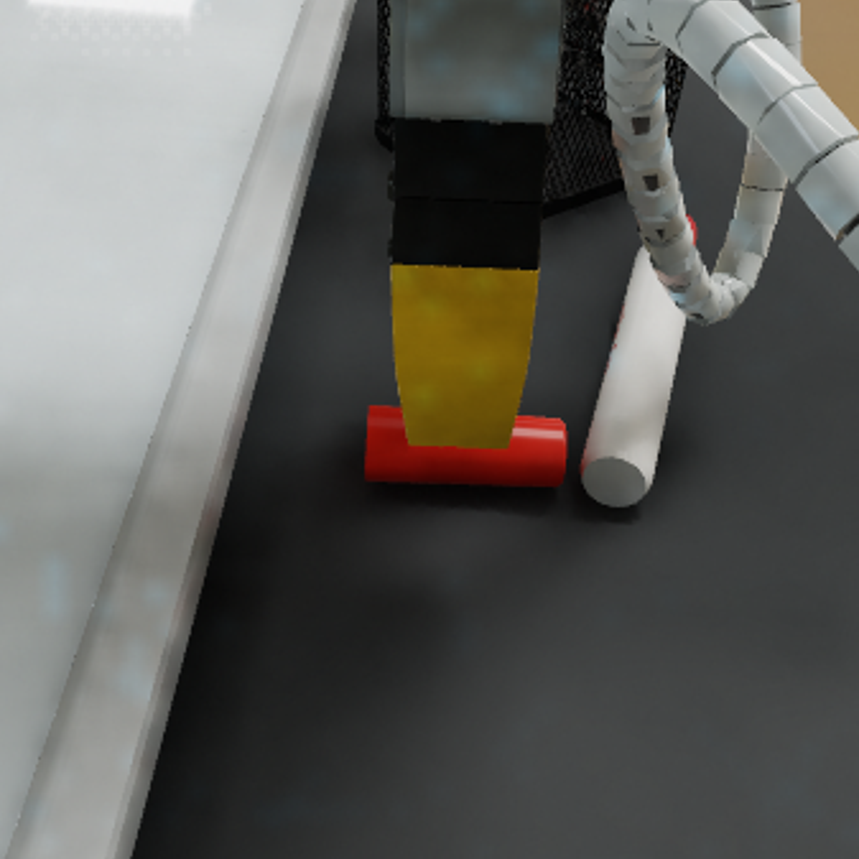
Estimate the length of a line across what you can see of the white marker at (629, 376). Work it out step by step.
Actual span ≈ 1.6 cm
Endpoints: (606, 370), (672, 387)
Span in pixels = √((672 − 606)² + (387 − 370)²) = 68 px
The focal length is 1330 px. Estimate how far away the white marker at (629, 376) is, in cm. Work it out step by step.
Distance from the camera = focal length × actual span ÷ span in pixels = 1330 × 1.6 ÷ 68 = 31.3 cm
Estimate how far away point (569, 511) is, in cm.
29.2
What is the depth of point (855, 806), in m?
0.234
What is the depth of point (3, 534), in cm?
26.1
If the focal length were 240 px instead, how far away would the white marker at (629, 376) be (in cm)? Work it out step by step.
Distance from the camera = focal length × actual span ÷ span in pixels = 240 × 1.6 ÷ 68 = 5.6 cm
